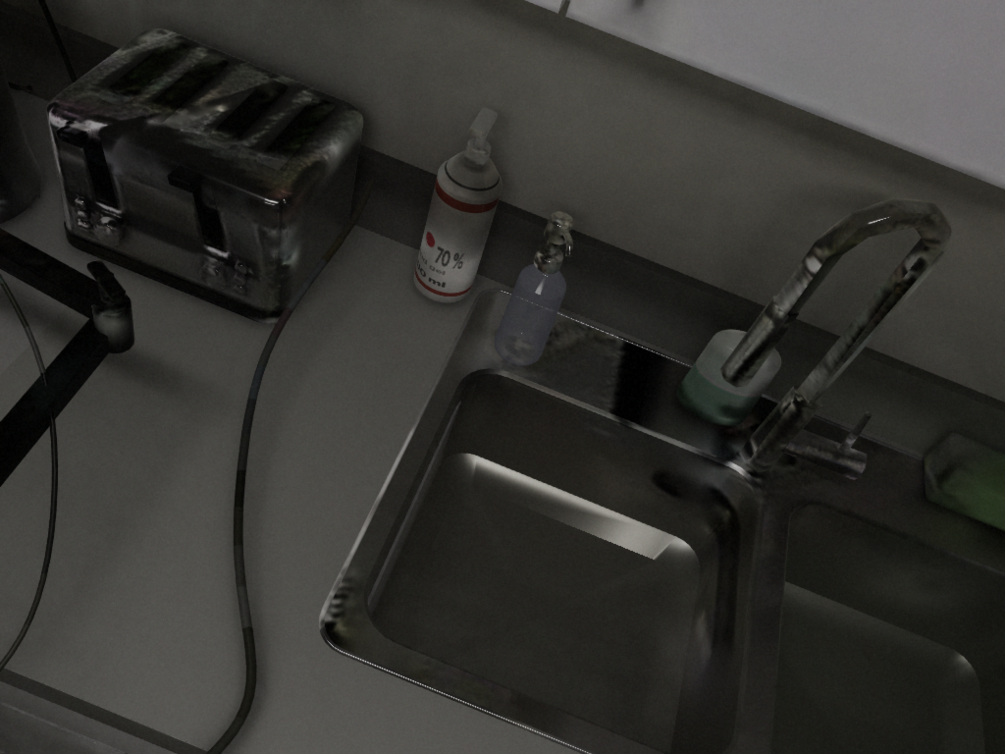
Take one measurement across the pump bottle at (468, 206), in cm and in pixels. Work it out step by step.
Physical size ≈ 7.1 cm
Endpoints: (431, 198), (494, 212)
Apparent size = √((494 − 431)² + (212 − 198)²) = 65 px
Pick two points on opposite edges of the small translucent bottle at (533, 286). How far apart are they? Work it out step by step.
Physical size ≈ 5.4 cm
Endpoints: (517, 280), (563, 297)
Apparent size = √((563 − 517)² + (297 − 280)²) = 49 px
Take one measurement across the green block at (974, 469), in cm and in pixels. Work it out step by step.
Physical size ≈ 8.5 cm
Endpoints: (957, 512), (984, 445)
Apparent size = √((984 − 957)² + (512 − 445)²) = 72 px
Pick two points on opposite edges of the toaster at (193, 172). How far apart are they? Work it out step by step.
Physical size ≈ 26.3 cm
Endpoints: (151, 278), (239, 59)
Apparent size = √((239 − 151)² + (278 − 59)²) = 236 px
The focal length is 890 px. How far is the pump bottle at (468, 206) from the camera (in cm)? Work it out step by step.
Distance from the camera = focal length × physical size ÷ apparent size = 890 × 7.1 ÷ 65 = 97.2 cm
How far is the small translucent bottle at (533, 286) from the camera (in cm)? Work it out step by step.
Distance from the camera = focal length × physical size ÷ apparent size = 890 × 5.4 ÷ 49 = 98.1 cm
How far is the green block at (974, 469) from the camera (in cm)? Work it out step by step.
Distance from the camera = focal length × physical size ÷ apparent size = 890 × 8.5 ÷ 72 = 105.1 cm
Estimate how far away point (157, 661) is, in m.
0.73
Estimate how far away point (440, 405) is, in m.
0.97
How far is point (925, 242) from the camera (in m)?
0.76
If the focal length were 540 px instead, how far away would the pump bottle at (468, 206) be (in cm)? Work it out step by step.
Distance from the camera = focal length × physical size ÷ apparent size = 540 × 7.1 ÷ 65 = 59.0 cm
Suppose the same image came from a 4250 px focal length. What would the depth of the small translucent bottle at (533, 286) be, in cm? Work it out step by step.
Distance from the camera = focal length × physical size ÷ apparent size = 4250 × 5.4 ÷ 49 = 468.4 cm
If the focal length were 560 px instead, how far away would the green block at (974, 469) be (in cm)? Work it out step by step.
Distance from the camera = focal length × physical size ÷ apparent size = 560 × 8.5 ÷ 72 = 66.1 cm
